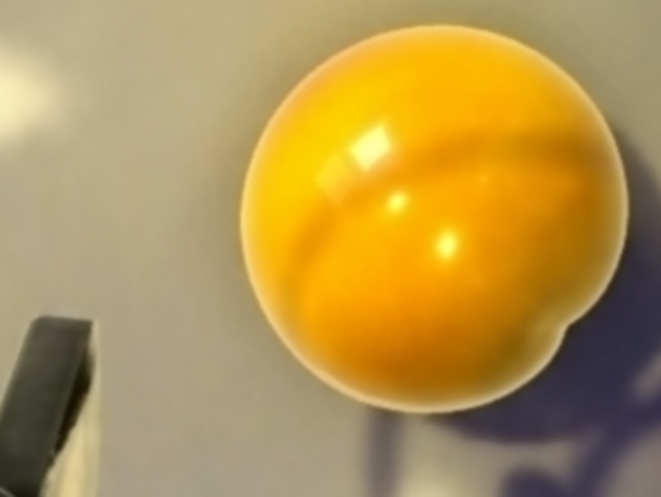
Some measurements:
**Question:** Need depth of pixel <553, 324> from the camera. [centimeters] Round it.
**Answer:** 24 cm

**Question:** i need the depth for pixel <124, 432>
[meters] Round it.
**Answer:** 0.29 m

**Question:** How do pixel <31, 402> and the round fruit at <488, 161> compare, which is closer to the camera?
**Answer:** pixel <31, 402>

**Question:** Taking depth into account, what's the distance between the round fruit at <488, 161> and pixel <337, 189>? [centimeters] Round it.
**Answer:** 2 cm

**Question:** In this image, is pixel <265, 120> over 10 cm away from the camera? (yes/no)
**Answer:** yes

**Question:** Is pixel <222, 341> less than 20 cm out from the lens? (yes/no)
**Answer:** no

